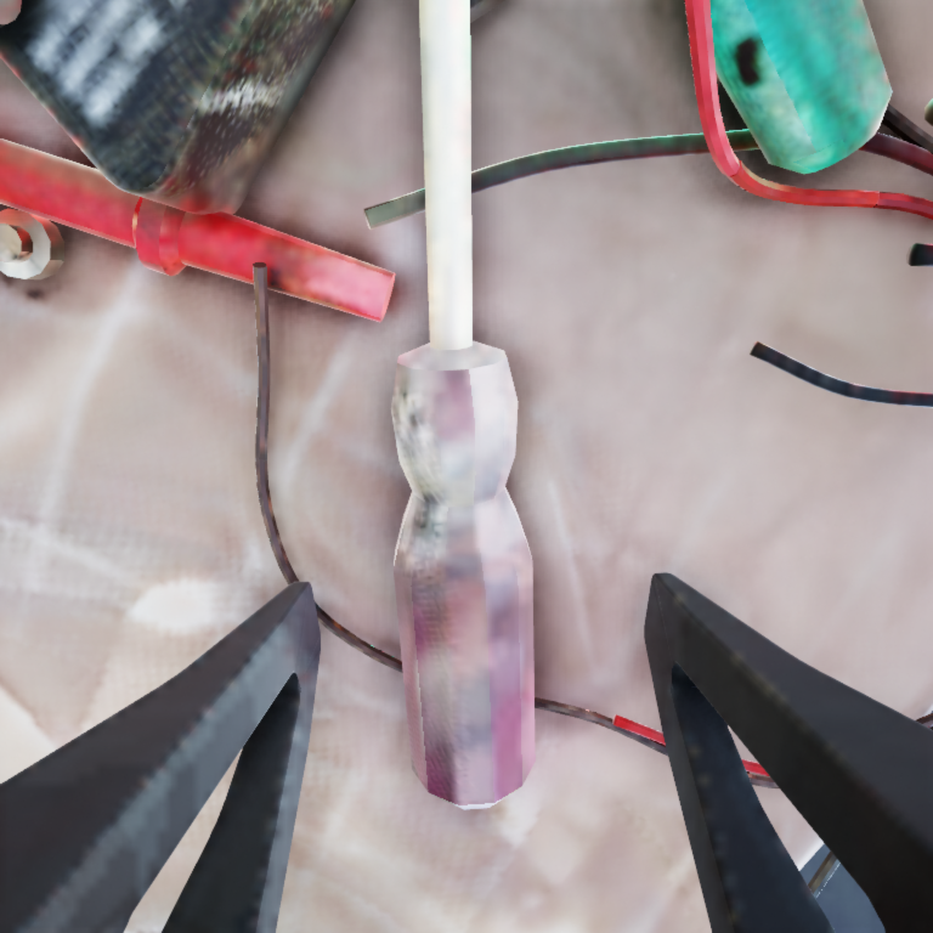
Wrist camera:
What left/right and up/down correction puts the red test probe near (292, 275) dead ahead of the jaws, in m? Return JSON. Count right and up as positive.

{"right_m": -0.030, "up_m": 0.050}

Is the surface at (247, 361) to the gripper's left or to its right? Return JSON.

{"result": "left"}

For alignment with the surface at (887, 143), how much vertical motion in the tool frame does the gripper need, in m? Return JSON. Count up as positive.

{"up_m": 0.068}

How far should the hand move laterally to line up with the surface at (107, 454), in m? Return JSON. Positive means right.

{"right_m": -0.068}

Tell me whether the surface at (887, 143) is left or right of the end effector. Return JSON.

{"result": "right"}

if the hand moves 0.01 m straight ahead, does it still fall short of the red test probe near (292, 275)
Return JSON.

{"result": true}

In the camera on the hand, the surface at (107, 454) is how much up or down from the gripper center line, in m? Return JSON. Positive means up.

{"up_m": 0.018}

Along the approach axis only, how far from the fingertips to the surface at (247, 361), in m? Return JSON.

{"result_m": 0.026}

